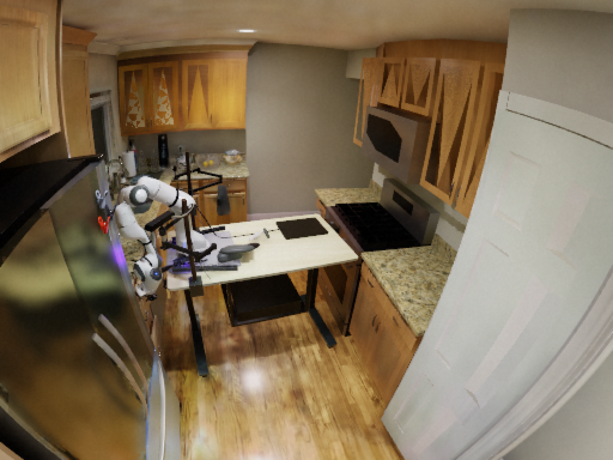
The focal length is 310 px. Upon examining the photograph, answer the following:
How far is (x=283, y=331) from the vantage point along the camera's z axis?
2.548 metres

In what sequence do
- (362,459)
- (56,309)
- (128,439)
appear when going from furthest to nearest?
(362,459) > (128,439) > (56,309)

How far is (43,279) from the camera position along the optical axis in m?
0.546

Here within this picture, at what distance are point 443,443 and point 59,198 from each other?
191.2 centimetres

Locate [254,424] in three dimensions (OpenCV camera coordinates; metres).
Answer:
(-0.350, 1.307, 1.746)

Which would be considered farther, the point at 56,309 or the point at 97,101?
the point at 97,101

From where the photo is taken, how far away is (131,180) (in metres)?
3.000

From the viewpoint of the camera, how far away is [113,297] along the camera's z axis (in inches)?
39.31

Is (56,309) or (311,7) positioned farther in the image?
(311,7)

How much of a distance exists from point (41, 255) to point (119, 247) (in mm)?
589

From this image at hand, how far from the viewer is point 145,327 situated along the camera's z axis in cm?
135.8

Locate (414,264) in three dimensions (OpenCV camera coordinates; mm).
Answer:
(746, 235, 2005)

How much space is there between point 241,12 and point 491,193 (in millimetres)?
1690

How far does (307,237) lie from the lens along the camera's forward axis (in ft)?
7.144

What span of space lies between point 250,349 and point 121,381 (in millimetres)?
1486

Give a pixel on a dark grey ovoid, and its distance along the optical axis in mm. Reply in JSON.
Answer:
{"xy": [238, 250], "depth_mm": 1783}

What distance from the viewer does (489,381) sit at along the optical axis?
97.0 centimetres

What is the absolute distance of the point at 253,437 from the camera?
5.433 feet

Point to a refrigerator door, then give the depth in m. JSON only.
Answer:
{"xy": [113, 285], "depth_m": 1.010}
